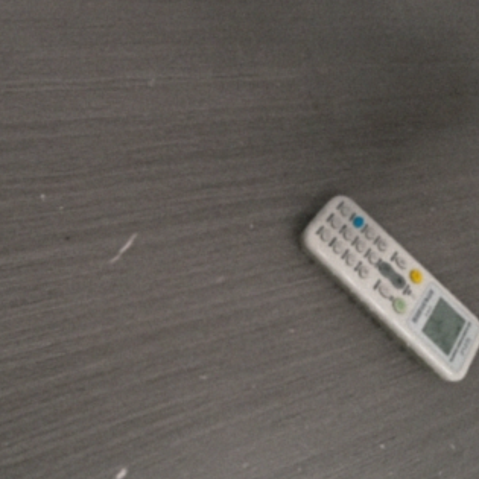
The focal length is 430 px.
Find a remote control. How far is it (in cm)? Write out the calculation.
Pixel: (374, 265)
Opposite edges: (316, 214), (471, 362)
Size in the image = sqrt((471 - 316)**2 + (362 - 214)**2) = 214 px
Actual size ~ 13.2 cm
Depth = focal length * actual size / size in the image = 430 * 13.2 / 214 = 26.5 cm
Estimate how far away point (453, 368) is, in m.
0.262
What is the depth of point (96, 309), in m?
0.240
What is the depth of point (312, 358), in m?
0.263
